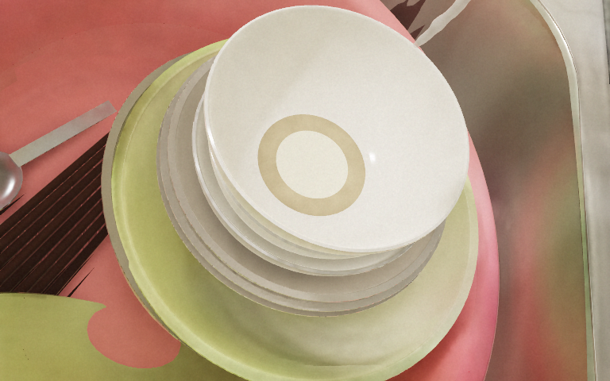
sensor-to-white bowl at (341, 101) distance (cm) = 41.6
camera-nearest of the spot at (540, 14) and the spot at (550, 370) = spot at (550, 370)
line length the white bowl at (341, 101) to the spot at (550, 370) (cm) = 17.8
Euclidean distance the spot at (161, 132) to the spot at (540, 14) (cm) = 23.8
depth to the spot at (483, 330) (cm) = 41.5
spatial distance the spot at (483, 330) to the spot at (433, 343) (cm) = 3.2
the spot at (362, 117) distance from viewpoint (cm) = 41.6
